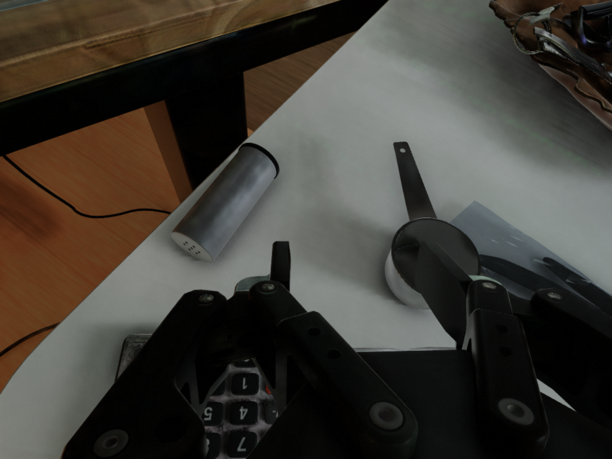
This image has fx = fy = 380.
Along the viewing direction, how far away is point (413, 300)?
~23.2 centimeters.

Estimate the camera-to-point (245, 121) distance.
~53.0 centimeters.

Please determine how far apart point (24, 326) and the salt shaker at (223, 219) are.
~94.9 centimeters.

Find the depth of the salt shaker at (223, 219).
~23.3 centimeters.

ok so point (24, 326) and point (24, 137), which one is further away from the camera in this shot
Point (24, 326).

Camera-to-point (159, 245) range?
~25.2 centimeters.

